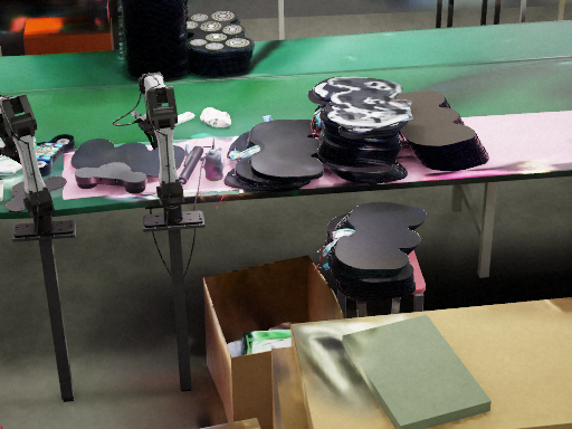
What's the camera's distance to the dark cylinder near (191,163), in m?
4.63
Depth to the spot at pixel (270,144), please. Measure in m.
4.66
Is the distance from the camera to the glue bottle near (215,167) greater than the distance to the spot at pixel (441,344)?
Yes
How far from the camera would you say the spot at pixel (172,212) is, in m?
4.31
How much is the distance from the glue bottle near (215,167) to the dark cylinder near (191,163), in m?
0.11
